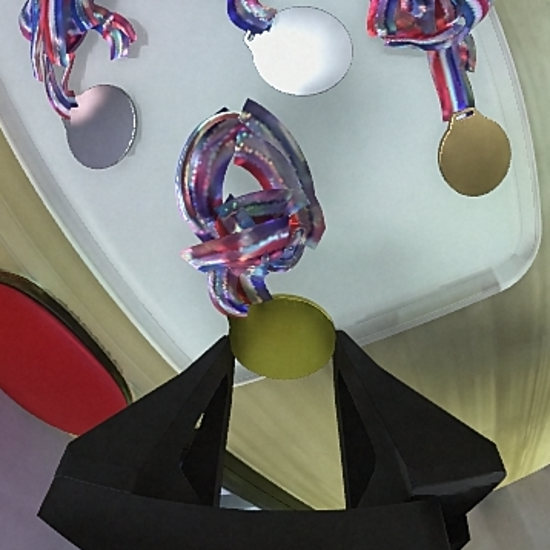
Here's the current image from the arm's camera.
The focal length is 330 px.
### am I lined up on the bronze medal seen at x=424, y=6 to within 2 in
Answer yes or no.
no

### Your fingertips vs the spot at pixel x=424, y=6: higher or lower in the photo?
lower

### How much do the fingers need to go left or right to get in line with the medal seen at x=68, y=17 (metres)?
0.088 m left

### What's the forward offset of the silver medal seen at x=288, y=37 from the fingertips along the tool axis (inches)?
1.8 in

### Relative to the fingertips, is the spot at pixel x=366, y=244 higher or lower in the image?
higher

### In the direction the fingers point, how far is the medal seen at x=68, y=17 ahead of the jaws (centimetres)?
3.4 cm

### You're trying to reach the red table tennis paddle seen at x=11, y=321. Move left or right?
left

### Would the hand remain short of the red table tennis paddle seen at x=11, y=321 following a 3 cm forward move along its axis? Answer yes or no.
yes

